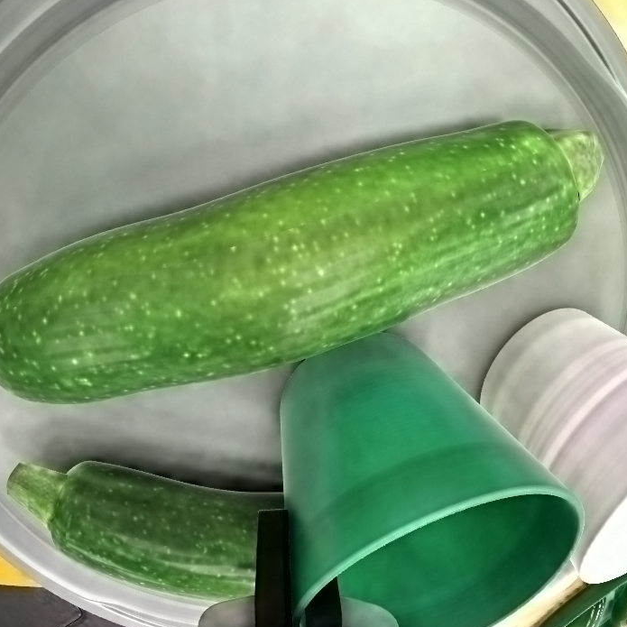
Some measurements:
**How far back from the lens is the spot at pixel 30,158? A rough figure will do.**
11 centimeters

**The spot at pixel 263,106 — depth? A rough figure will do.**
12 centimeters

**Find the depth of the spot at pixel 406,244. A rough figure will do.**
10 centimeters

